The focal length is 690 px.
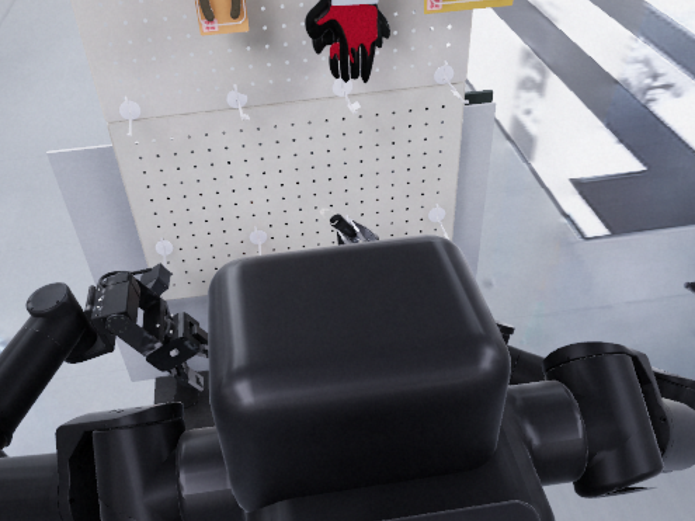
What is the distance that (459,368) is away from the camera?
0.505m

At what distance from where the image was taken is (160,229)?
4.149 ft

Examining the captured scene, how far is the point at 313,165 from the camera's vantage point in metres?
1.232

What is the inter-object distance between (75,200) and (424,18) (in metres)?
0.683

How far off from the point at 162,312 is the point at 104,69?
1.253ft

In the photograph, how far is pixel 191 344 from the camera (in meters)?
1.036

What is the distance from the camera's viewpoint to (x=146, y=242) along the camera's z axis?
1.278 meters

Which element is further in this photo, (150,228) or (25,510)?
(150,228)

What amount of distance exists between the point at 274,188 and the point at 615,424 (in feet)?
2.510

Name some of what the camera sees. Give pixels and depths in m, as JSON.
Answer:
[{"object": "cutters", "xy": [216, 4], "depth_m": 0.955}, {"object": "work gloves", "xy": [360, 21], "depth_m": 0.987}]

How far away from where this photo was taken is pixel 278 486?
0.545 metres

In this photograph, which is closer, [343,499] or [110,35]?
[343,499]

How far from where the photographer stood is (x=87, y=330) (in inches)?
39.55

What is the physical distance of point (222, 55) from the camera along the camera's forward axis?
42.52 inches

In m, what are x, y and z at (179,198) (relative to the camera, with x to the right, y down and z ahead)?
(-0.300, -0.109, 1.229)

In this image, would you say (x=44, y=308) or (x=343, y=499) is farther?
(x=44, y=308)

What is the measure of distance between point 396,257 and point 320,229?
742mm

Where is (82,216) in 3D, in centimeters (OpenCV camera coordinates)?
(-49.0, -8.0, 126.7)
